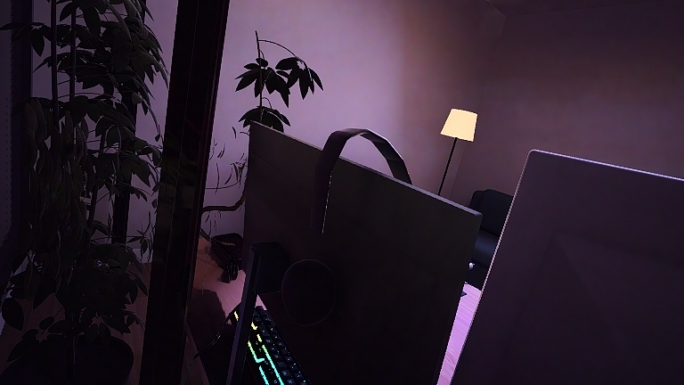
Query: What's the z-distance of the potted plant at (280, 83) from the camera, in cm?
Result: 87.1 cm
Query: Compared with the headset at (305, 308), is point (480, 333) farther from the camera? (Y/N)
Result: N
Query: Please report how much more distance separates the camera from point (245, 365) than from point (599, 193). In cm, please.
Result: 38.7 cm
Query: Point (574, 173) is how far from the camera, in cm?
Result: 19.4 cm
Query: Point (210, 263) is how far from the camera, in cm?
Result: 89.2 cm
Query: please estimate depth for point (362, 279)
In cm, please.
Result: 33.2 cm
